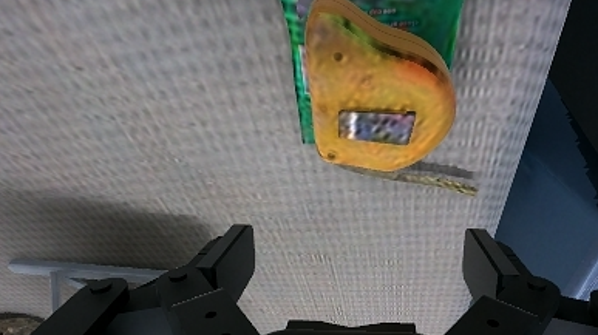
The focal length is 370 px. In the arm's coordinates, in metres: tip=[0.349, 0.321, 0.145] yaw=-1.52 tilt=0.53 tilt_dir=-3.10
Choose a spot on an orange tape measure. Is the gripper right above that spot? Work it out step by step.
Orange tape measure: pixel (397, 82)
Spot straight below the gripper: (360, 164)
Error right in the image ≈ 0.017 m
Error up in the image ≈ 0.049 m
Image right, in the arm's axes = (cos(yaw), sin(yaw)) = (cos(-1.52), sin(-1.52)) = (0.051, -0.999)
Image up, in the arm's axes = (-sin(yaw), cos(yaw)) = (0.999, 0.051)
Move = error right × image right + error up × image up = 0.017 × (0.051, -0.999) + 0.049 × (0.999, 0.051) = (0.050, -0.014) m
New position = tip + move = (0.349, 0.321) + (0.050, -0.014) = (0.399, 0.307) m
Length of the move = √(0.050² + (-0.014)²) = 0.052 m
Lined up (within 0.02 m)? 0.052 ≥ 0.02, so no
